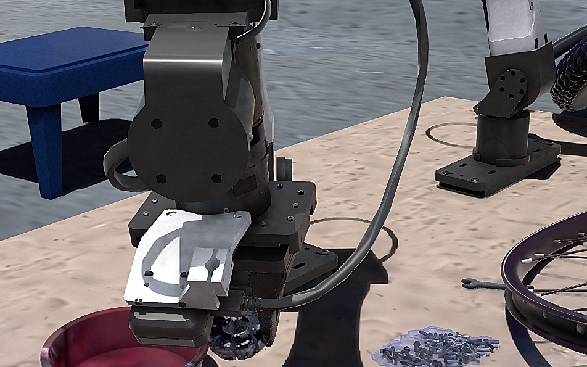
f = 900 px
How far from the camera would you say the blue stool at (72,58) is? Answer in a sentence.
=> Measured from the camera, the blue stool at (72,58) is 114.6 cm away.
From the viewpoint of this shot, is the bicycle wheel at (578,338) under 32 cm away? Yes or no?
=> no
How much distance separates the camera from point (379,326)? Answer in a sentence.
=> In camera coordinates, point (379,326) has a depth of 76.5 cm.
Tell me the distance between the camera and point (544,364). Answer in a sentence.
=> In this image, the depth of point (544,364) is roughly 70.5 cm.
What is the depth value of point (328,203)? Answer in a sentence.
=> The depth at point (328,203) is 104.3 cm.
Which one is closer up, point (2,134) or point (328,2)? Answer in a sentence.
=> Measured from the camera, the closer of point (2,134) and point (328,2) is point (2,134).
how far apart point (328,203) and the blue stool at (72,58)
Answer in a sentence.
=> The direct distance between point (328,203) and the blue stool at (72,58) works out to 38.4 cm.
